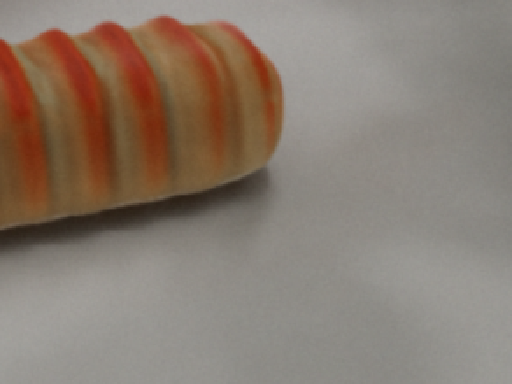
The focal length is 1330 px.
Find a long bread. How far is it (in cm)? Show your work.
Pixel: (6, 102)
Edges: (8, 44), (37, 224)
Size in the image = sqrt((37 - 8)**2 + (224 - 44)**2) = 182 px
Physical size ~ 5.1 cm
Depth = focal length * physical size / size in the image = 1330 * 5.1 / 182 = 37.3 cm
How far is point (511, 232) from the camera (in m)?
0.363
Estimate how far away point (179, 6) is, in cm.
53.0
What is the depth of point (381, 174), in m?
0.395
